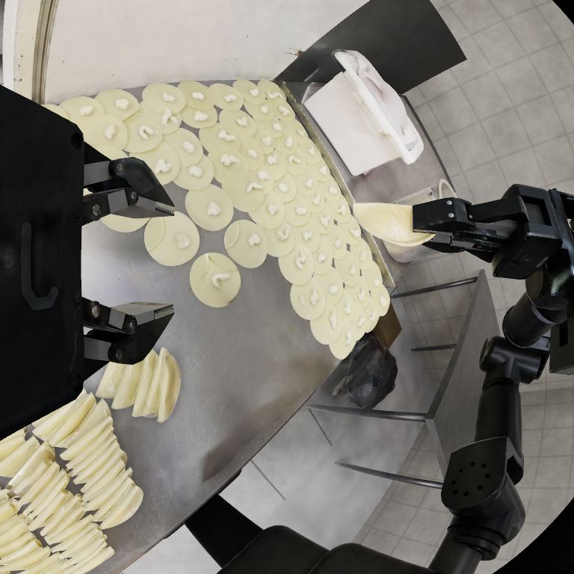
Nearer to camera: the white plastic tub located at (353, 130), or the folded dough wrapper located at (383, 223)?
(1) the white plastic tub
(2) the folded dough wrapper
(2)
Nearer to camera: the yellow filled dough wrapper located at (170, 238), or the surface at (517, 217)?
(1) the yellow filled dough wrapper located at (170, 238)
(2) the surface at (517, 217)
(2)
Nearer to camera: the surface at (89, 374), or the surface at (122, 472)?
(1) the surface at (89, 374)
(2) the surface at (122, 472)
(1)
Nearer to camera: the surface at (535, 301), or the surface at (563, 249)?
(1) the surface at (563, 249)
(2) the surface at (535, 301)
(1)
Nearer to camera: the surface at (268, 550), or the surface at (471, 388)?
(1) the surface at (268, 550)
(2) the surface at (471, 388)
(1)
